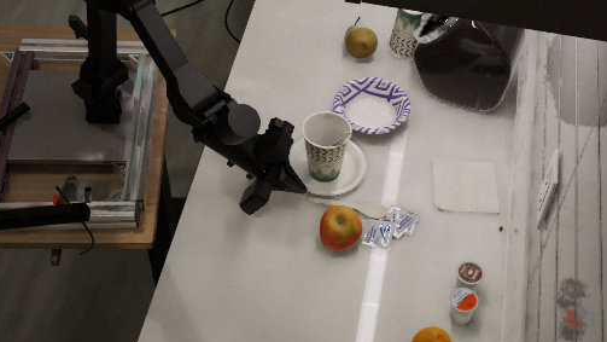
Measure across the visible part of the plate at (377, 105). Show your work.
True size ≈ 15.4 cm
Edges: (333, 105), (411, 105)
Apparent size = 411 - 333 = 78 px
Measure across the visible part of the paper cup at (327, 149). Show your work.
True size ≈ 13.2 cm
Edges: (327, 111), (327, 182)
Apparent size = 182 - 111 = 71 px
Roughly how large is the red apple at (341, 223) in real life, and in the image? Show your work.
True size ≈ 7.7 cm
Edges: (341, 205), (341, 250)
Apparent size = 250 - 205 = 45 px
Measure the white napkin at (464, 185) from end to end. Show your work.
True size ≈ 11.9 cm
Edges: (434, 184), (496, 188)
Apparent size = sqrt((496 - 434)^2 + (188 - 184)^2) = 62 px
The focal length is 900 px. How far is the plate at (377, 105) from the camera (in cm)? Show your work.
Depth = focal length * true size / apparent size = 900 * 15.4 / 78 = 177.7 cm
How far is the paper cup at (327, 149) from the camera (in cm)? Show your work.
Depth = focal length * true size / apparent size = 900 * 13.2 / 71 = 167.3 cm
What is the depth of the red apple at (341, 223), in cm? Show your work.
Depth = focal length * true size / apparent size = 900 * 7.7 / 45 = 154.0 cm
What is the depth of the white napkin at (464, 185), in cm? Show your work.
Depth = focal length * true size / apparent size = 900 * 11.9 / 62 = 172.7 cm
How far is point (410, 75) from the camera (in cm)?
187.2
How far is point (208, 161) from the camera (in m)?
1.681
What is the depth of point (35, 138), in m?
1.749
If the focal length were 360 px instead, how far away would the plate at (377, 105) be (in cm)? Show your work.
Depth = focal length * true size / apparent size = 360 * 15.4 / 78 = 71.1 cm
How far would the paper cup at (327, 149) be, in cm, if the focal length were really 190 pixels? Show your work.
Depth = focal length * true size / apparent size = 190 * 13.2 / 71 = 35.3 cm
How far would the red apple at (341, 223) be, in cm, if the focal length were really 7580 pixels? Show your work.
Depth = focal length * true size / apparent size = 7580 * 7.7 / 45 = 1297.0 cm
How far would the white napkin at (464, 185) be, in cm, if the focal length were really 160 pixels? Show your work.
Depth = focal length * true size / apparent size = 160 * 11.9 / 62 = 30.7 cm
